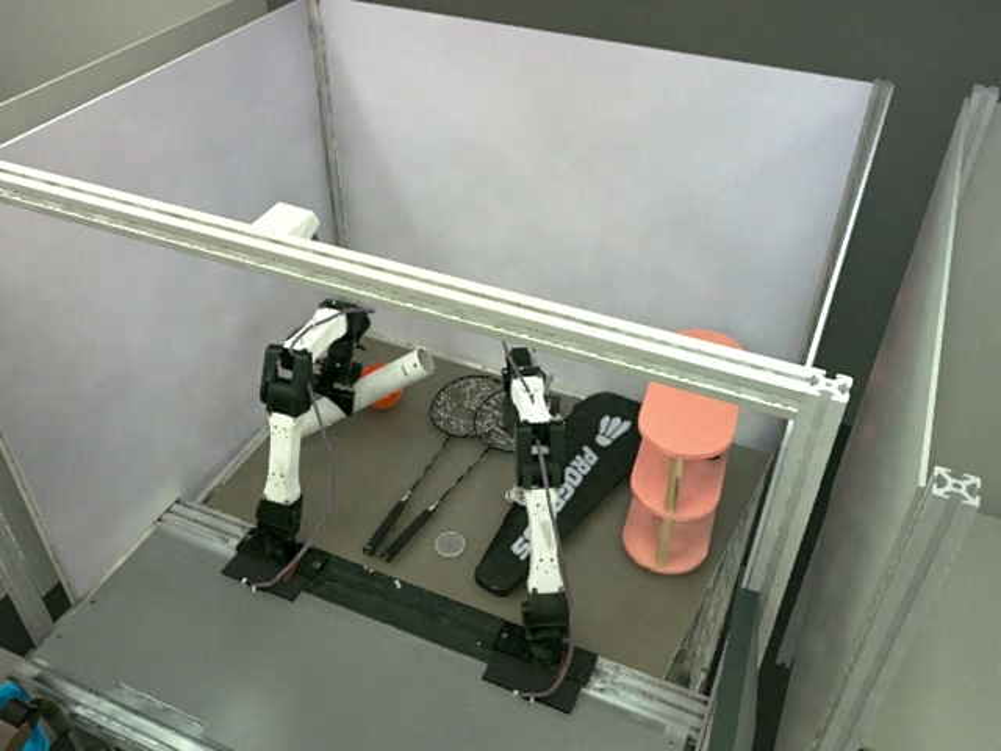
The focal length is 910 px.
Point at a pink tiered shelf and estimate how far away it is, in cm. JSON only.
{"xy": [676, 517], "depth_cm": 183.2}
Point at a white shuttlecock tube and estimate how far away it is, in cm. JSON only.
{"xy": [380, 382], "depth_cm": 208.1}
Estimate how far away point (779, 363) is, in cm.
90.9
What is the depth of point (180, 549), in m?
1.985
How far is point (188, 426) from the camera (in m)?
2.068
